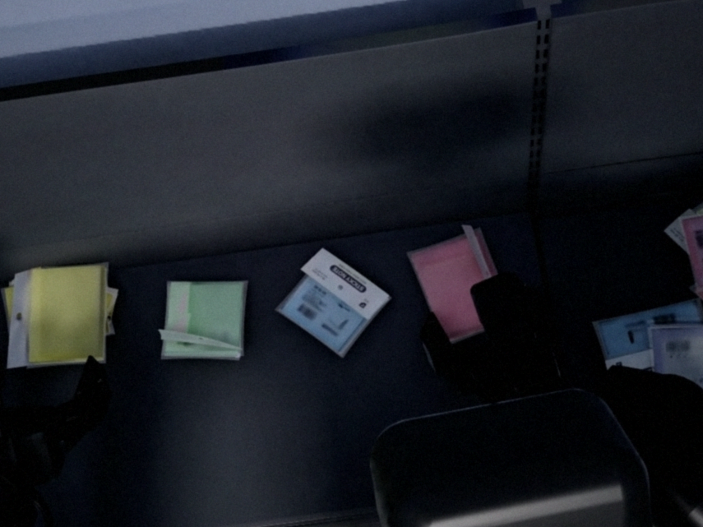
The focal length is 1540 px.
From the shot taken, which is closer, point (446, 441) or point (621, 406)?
point (446, 441)

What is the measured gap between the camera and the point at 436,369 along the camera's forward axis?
1.521 metres

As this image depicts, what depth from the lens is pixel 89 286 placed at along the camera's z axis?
1.600 meters

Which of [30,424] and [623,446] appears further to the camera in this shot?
[30,424]

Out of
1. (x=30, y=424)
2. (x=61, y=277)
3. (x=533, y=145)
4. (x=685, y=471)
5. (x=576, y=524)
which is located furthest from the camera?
(x=61, y=277)

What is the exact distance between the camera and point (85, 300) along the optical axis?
159.5 cm

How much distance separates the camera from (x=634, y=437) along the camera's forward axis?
127.9cm

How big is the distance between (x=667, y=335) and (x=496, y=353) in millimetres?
243

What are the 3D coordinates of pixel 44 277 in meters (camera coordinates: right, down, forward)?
(-0.322, 0.015, 1.608)

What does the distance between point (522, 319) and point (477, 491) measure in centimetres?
54.3

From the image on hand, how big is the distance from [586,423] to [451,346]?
633mm

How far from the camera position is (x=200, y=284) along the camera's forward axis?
5.287ft

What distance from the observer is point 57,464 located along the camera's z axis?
137.4cm

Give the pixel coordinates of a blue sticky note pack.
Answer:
[316, 314]

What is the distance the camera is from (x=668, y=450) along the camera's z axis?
127.8cm

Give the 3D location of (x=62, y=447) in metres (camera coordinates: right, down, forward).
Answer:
(-0.259, 0.165, 1.371)

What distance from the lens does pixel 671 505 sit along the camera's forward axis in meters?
1.270

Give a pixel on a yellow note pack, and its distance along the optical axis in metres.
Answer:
(76,317), 1.588 metres

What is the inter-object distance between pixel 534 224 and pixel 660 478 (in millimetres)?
435
